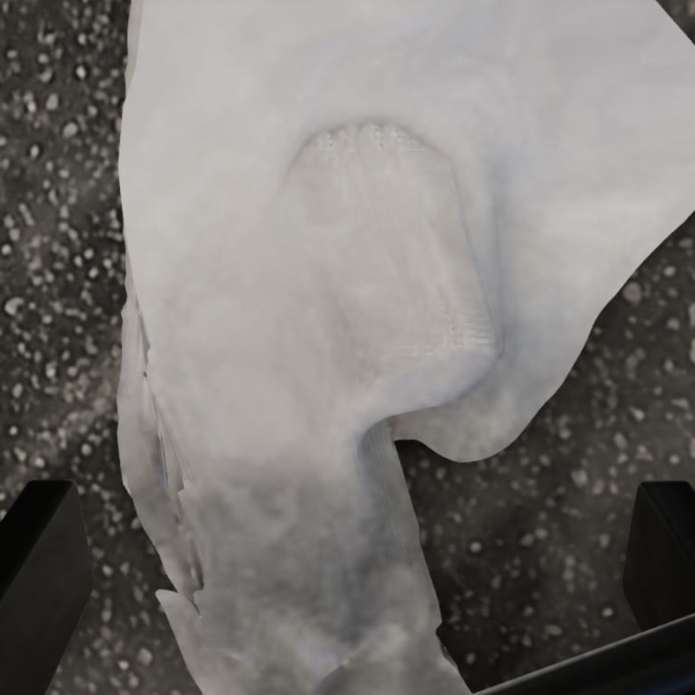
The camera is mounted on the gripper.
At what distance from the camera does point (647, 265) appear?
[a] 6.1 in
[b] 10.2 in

a

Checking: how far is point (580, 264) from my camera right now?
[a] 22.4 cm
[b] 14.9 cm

b

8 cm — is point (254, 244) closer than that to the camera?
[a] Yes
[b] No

b

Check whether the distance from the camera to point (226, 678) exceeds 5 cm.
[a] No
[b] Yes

b

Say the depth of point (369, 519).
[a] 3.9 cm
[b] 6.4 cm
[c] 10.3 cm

c

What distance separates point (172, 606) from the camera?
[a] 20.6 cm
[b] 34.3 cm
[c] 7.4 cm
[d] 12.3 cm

d

